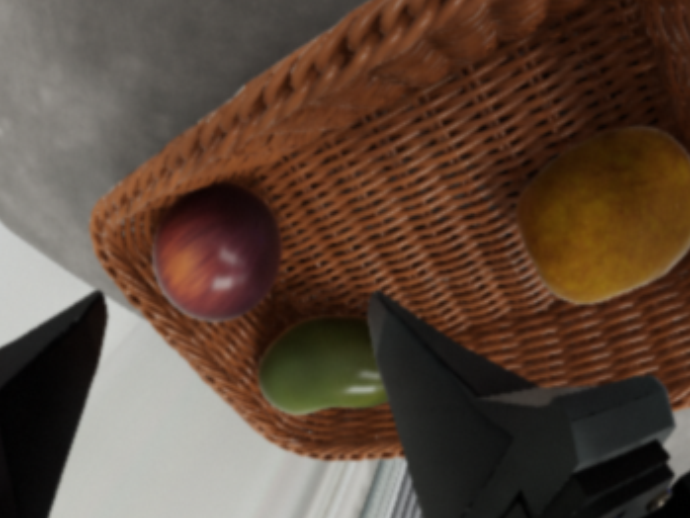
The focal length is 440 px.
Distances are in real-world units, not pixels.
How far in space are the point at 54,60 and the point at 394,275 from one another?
0.775 feet

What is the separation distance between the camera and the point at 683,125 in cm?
13.1

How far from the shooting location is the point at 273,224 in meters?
0.195

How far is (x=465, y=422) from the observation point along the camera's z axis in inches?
3.36

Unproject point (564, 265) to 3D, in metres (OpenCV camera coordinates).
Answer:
(0.071, 0.004, 0.133)

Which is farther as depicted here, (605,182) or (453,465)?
(605,182)

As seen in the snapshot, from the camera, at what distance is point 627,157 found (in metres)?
0.122

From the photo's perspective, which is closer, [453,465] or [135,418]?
[453,465]

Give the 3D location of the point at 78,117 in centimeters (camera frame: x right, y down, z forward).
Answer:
(-16.6, -8.6, 23.0)

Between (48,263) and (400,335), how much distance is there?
589 mm

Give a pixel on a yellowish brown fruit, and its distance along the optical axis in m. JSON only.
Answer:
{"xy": [607, 248], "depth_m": 0.125}

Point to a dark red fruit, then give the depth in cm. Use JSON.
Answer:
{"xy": [240, 265], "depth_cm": 17.9}

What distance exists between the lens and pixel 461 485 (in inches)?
3.33

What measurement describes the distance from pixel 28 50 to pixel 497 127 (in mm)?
276

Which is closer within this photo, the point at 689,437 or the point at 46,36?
the point at 46,36

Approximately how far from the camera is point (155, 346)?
91.9 centimetres

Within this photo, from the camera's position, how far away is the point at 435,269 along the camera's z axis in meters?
0.211

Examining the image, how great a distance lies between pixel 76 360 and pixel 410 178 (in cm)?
14.3

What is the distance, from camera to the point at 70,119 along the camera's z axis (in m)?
0.233
